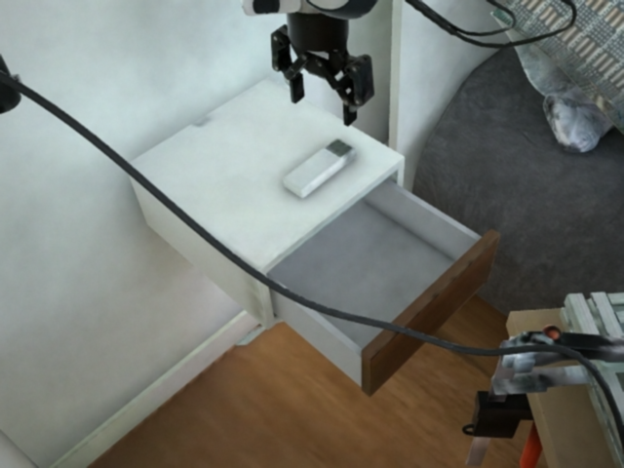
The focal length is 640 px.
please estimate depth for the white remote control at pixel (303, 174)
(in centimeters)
94.0cm
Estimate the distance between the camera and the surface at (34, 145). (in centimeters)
87.3cm
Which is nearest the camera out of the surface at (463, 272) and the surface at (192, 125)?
the surface at (463, 272)
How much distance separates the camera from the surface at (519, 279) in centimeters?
122.3cm
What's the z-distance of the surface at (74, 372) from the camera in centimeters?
117.8cm
